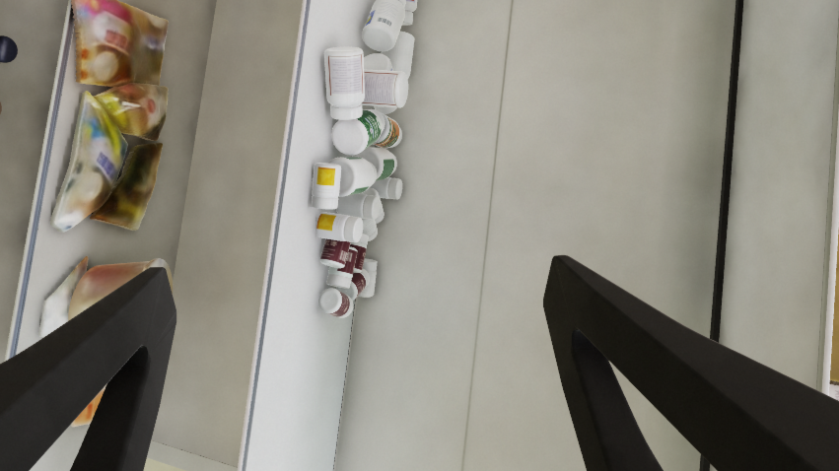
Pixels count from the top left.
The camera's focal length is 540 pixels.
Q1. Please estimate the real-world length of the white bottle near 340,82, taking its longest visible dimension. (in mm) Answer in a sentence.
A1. In the real world, the longest dimension of the white bottle near 340,82 is about 75 mm.

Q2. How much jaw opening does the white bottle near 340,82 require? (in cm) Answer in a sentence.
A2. The width across the white bottle near 340,82 works out to 4.6 cm.

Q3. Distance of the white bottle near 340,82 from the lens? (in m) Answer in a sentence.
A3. The white bottle near 340,82 has a depth from the camera of 0.639 m.

